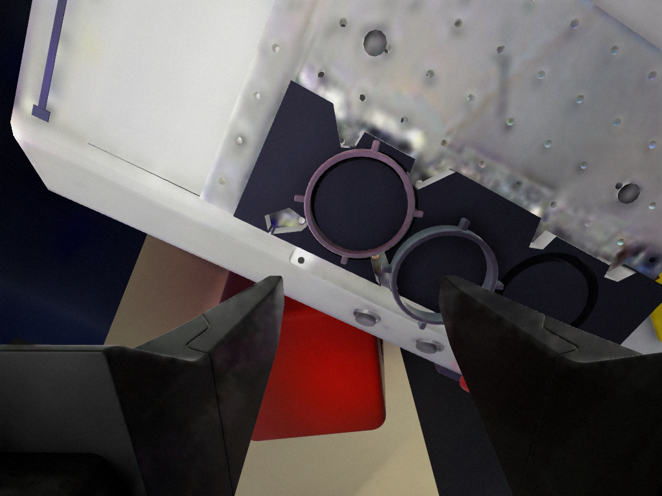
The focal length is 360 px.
<question>How far away does pixel (661, 287) sit from the point where this was shot?
A) 1.5 inches
B) 13.1 inches
C) 6.4 inches
D) 3.1 inches</question>
<answer>C) 6.4 inches</answer>
<question>how far away is pixel (247, 378) from the camera in this shot
A) 1.4 inches
B) 14.8 inches
C) 3.1 inches
D) 6.8 inches</question>
<answer>C) 3.1 inches</answer>
<question>Measure pixel (379, 418) to pixel (581, 222), straight line.
A) 32.1 inches
B) 22.0 inches</question>
<answer>B) 22.0 inches</answer>
